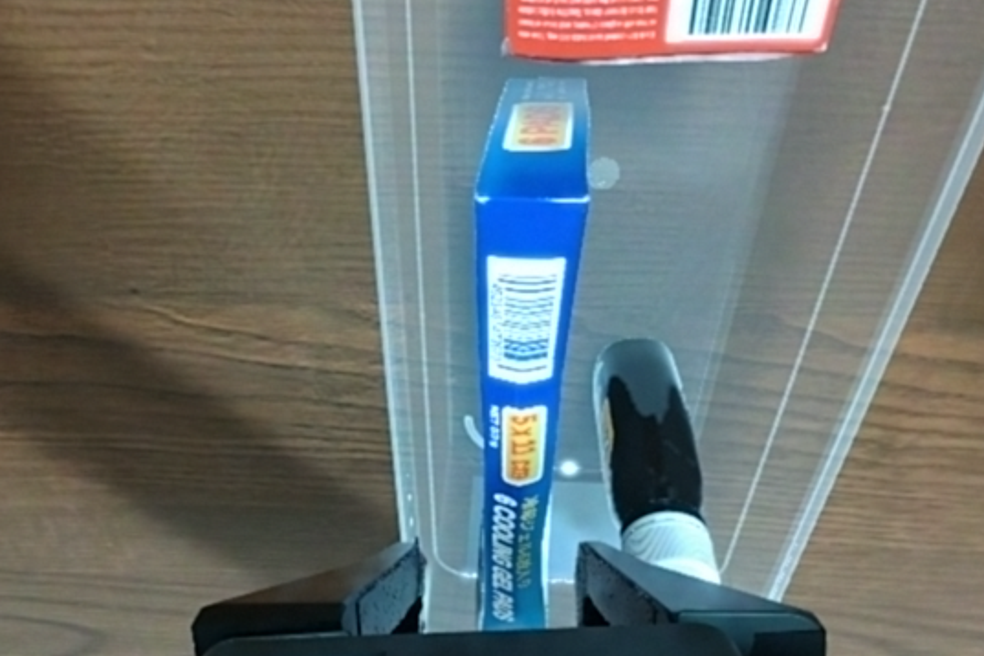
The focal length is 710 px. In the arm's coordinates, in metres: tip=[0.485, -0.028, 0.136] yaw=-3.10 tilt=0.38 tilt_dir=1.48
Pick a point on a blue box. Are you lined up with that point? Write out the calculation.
Blue box: at (517, 339)
Going straight down, the gripper lands at: (500, 458)
Error right in the picture ≈ 0.004 m
Error up in the picture ≈ 0.040 m
Picture right, in the arm's axes = (cos(yaw), sin(yaw)) = (cos(-3.10), sin(-3.10)) = (-0.999, -0.042)
Picture up, in the arm's axes = (-sin(yaw), cos(yaw)) = (0.042, -0.999)
Move = error right × picture right + error up × picture up = 0.004 × (-0.999, -0.042) + 0.040 × (0.042, -0.999) = (-0.002, -0.040) m
Goal = tip + move = (0.485, -0.028) + (-0.002, -0.040) = (0.483, -0.068) m
Distance to move = √((-0.002)² + (-0.040)²) = 0.040 m
Lined up (within 0.02 m)? 0.040 ≥ 0.02, so no
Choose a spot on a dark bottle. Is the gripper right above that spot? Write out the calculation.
Dark bottle: at (640, 449)
Going straight down, the gripper lands at: (500, 458)
Error right in the picture ≈ 0.049 m
Error up in the picture ≈ -0.028 m
Picture right, in the arm's axes = (cos(yaw), sin(yaw)) = (cos(-3.10), sin(-3.10)) = (-0.999, -0.042)
Picture up, in the arm's axes = (-sin(yaw), cos(yaw)) = (0.042, -0.999)
Move = error right × picture right + error up × picture up = 0.049 × (-0.999, -0.042) + (-0.028) × (0.042, -0.999) = (-0.050, 0.026) m
Goal = tip + move = (0.485, -0.028) + (-0.050, 0.026) = (0.435, -0.002) m
Distance to move = √((-0.050)² + 0.026²) = 0.056 m
Lined up (within 0.02 m)? 0.056 ≥ 0.02, so no
